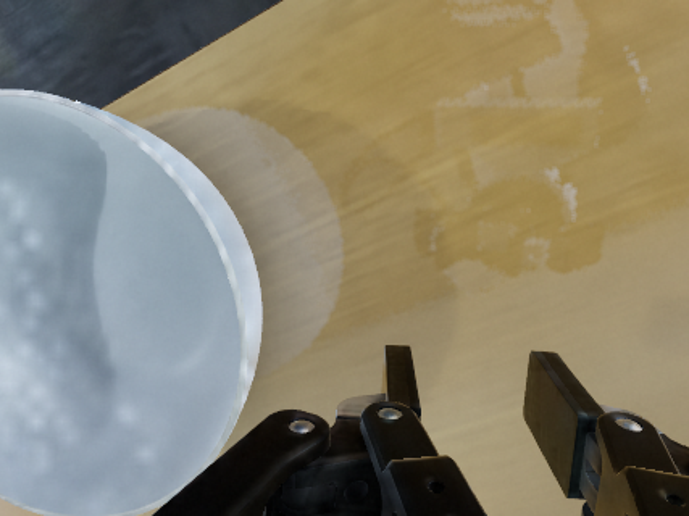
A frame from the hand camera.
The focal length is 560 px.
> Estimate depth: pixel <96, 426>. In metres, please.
0.280 metres from the camera.
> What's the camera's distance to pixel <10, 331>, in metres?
Roughly 0.286 metres.
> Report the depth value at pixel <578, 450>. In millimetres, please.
Looks like 126 millimetres.
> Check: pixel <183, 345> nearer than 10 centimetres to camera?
no
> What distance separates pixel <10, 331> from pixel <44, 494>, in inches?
Estimated: 3.4 inches.
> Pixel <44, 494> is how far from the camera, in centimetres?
Roughly 24.7 centimetres.
